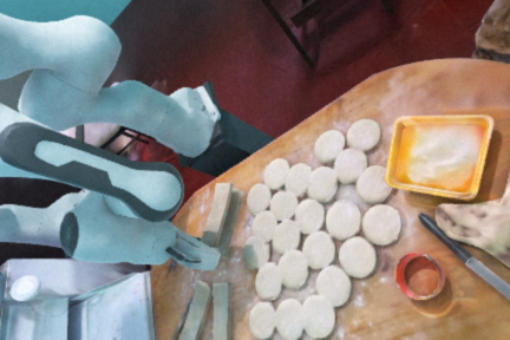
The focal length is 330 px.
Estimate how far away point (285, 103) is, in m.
1.782
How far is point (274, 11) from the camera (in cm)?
155.1
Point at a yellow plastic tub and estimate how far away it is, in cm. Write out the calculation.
Position in the image: (461, 145)
Edges: (390, 143), (485, 159)
Span in pixels = sqrt((485 - 390)^2 + (159 - 143)^2) = 96 px
Real span: about 15.1 cm
Depth = focal length * real span / span in pixels = 330 * 15.1 / 96 = 51.9 cm
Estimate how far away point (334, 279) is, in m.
0.615
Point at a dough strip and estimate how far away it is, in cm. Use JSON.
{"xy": [222, 207], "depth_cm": 76.9}
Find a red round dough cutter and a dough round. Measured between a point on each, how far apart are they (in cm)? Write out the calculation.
Red round dough cutter: pixel (403, 261), depth: about 54.0 cm
Dough round: pixel (361, 137), depth: about 66.4 cm
Gap across the image: about 21.6 cm
Depth gap = 66.4 - 54.0 = 12.4 cm
Distance = sqrt(gap across the image^2 + depth gap^2) = sqrt(21.6^2 + 12.4^2) = 24.9 cm
